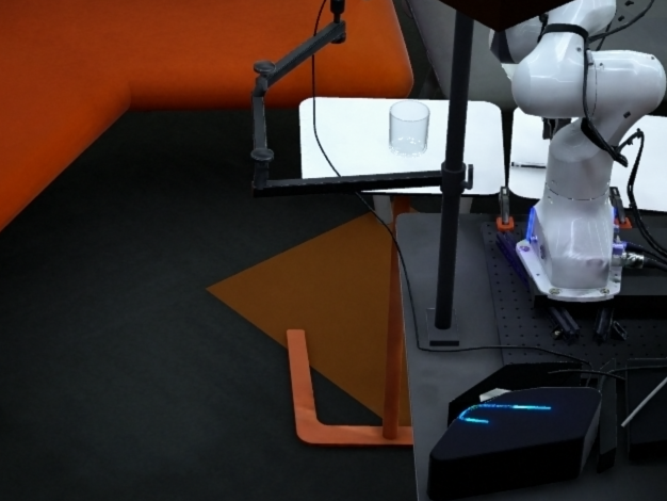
Q: nearer the camera? the clear glass located at (415, 142) or the black angular computer located at (465, 456)
A: black angular computer
Q: How far is the spot at pixel (226, 405) from me, looking through this camera in cm? Just the number.
A: 457
Q: Relative to the camera, is the spot at pixel (66, 471) farther off than the spot at pixel (538, 343)? True or false?
A: True.
Q: Which is closer: the spot at pixel (44, 269), the spot at pixel (606, 241)?
A: spot at pixel (606, 241)
Q: Camera distance of the spot at pixel (305, 95) in cm? Just the number.
A: 487
Q: The spot at pixel (395, 322) is how far from the camera in cm? Just the number.
A: 433
Q: I want to know how far the clear glass located at (415, 142) is from the black angular computer located at (465, 456). In cm, please. Just the number.
A: 117
